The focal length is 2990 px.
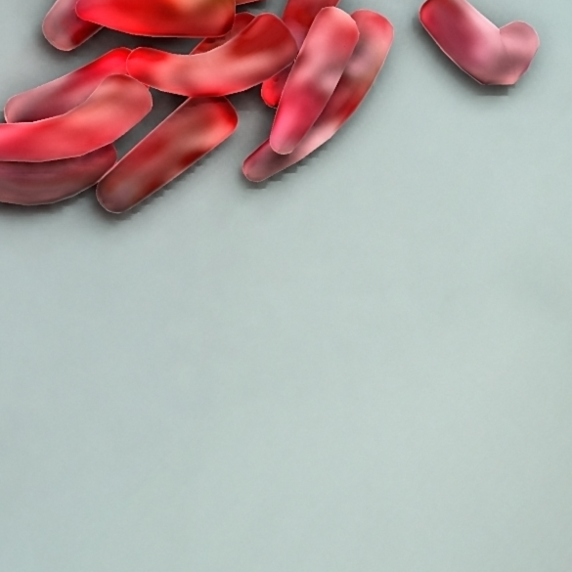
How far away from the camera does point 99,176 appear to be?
0.544 metres

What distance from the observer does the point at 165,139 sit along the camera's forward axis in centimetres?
55.0

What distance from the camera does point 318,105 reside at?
56.1cm

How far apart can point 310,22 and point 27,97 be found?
0.062 meters

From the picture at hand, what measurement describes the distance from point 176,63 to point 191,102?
0.010 m

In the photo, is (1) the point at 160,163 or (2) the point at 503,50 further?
(2) the point at 503,50

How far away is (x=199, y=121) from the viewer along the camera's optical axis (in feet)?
1.818

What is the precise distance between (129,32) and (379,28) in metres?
0.053

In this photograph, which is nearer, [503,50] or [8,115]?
[8,115]

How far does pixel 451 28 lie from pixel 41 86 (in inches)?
3.50

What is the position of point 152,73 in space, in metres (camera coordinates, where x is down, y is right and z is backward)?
(-0.039, -0.024, -0.548)

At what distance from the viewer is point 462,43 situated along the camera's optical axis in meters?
0.587

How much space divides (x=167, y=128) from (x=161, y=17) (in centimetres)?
2.1

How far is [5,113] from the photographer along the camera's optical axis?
0.542 meters

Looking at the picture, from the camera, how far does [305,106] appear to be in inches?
21.99

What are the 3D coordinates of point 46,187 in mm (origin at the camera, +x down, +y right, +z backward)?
(-18, -43, -536)

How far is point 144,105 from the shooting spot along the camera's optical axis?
0.543 m

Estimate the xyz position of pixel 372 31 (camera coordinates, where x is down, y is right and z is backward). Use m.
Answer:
(-0.049, 0.017, -0.578)

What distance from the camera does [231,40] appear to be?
0.559 metres
